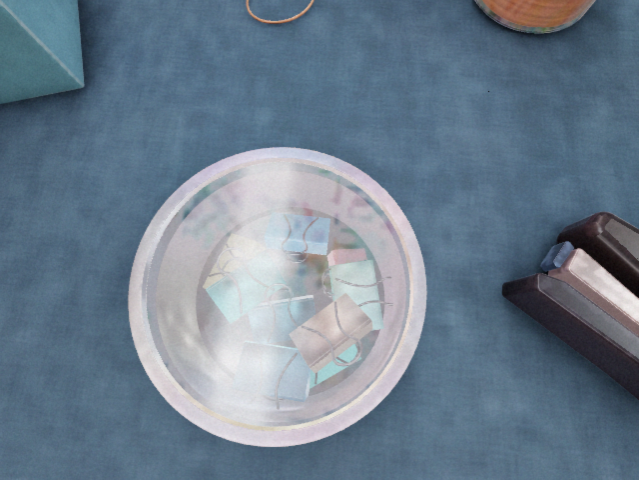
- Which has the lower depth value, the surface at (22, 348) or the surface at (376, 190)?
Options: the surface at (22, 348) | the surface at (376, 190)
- the surface at (376, 190)
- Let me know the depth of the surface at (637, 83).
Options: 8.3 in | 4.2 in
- 8.3 in
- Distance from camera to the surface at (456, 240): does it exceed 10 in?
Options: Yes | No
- No
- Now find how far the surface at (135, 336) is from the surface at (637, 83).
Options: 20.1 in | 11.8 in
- 11.8 in
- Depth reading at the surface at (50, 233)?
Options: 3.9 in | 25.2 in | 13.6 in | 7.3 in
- 7.3 in
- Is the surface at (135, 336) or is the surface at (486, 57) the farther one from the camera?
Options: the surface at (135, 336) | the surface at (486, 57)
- the surface at (486, 57)
